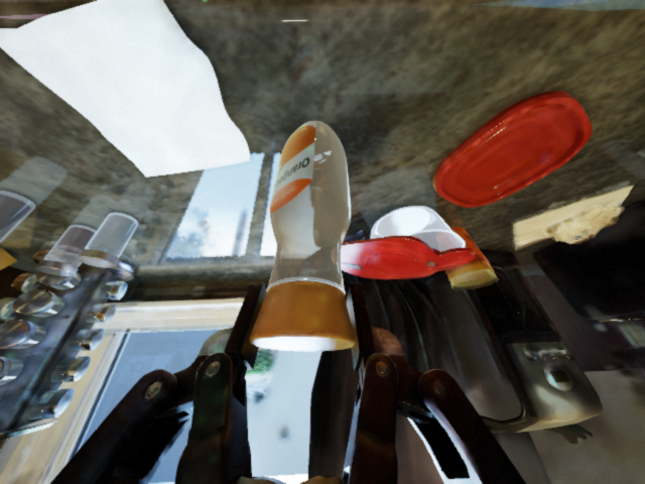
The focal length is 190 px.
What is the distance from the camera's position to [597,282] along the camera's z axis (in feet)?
1.371

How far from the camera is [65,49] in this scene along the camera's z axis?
0.537ft

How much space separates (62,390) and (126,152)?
0.523 meters

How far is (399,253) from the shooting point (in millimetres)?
299

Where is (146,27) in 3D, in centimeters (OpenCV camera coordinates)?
(-14.3, -17.4, 15.4)

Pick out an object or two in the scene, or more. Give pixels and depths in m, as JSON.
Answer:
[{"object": "shiny cylinder", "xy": [79, 366], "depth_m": 0.405}, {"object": "bottle", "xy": [299, 221], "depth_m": 0.112}, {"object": "white paper napkin", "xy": [171, 119], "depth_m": 0.213}, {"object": "red lid", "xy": [511, 156], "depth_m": 0.266}]

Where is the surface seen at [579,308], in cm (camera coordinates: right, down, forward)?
(60.7, 15.6, 44.9)

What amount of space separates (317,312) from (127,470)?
0.260 ft

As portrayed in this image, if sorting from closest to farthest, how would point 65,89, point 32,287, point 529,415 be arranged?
point 65,89 → point 529,415 → point 32,287

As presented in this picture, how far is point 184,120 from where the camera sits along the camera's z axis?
0.704 feet

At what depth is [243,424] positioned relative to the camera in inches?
2.87

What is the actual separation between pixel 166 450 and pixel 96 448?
2.5 cm

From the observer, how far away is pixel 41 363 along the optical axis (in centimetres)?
37.0

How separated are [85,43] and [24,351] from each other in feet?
1.871

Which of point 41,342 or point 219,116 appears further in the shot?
point 41,342

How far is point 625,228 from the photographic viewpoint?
1.226 feet

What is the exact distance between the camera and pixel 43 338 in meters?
0.384

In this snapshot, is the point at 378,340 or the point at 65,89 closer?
the point at 378,340
